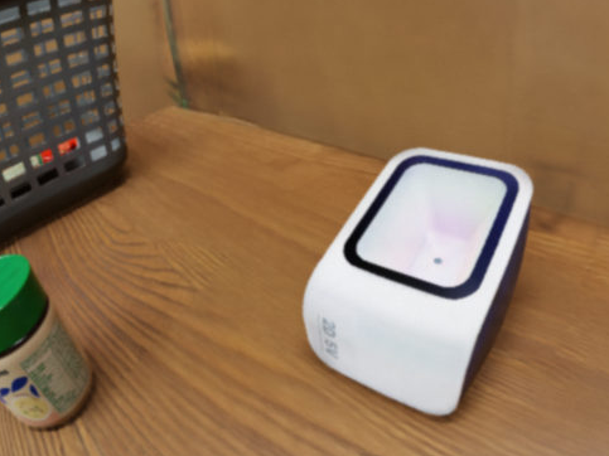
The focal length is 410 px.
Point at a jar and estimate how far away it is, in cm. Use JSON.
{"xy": [46, 379], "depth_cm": 15.4}
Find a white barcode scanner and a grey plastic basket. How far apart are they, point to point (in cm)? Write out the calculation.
White barcode scanner: at (454, 245), depth ≈ 23.6 cm
Grey plastic basket: at (23, 3), depth ≈ 28.7 cm
Gap across the image ≈ 44.5 cm
Depth gap = 28.7 - 23.6 = 5.1 cm
Straight-line distance = sqrt(gap across the image^2 + depth gap^2) = sqrt(44.5^2 + 5.1^2) = 44.8 cm
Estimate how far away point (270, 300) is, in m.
0.27
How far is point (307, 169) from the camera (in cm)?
45.8
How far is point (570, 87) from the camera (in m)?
0.29
